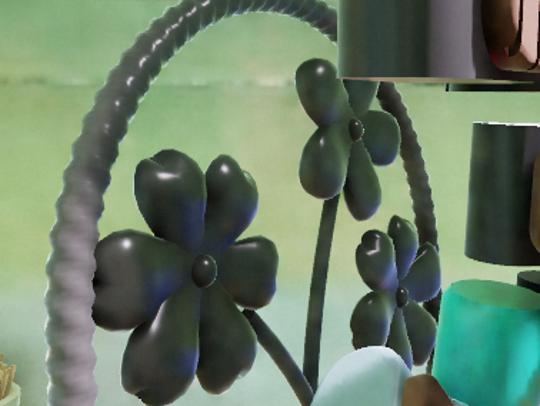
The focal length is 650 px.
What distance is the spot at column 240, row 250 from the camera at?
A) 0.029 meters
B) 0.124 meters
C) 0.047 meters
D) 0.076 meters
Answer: B
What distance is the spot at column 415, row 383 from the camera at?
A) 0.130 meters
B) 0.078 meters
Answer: B
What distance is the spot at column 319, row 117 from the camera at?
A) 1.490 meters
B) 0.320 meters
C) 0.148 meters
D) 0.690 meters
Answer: C
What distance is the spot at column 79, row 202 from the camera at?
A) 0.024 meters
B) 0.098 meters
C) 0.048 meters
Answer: B
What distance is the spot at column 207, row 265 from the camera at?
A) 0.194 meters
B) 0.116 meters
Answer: B
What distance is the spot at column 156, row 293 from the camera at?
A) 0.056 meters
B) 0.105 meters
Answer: B
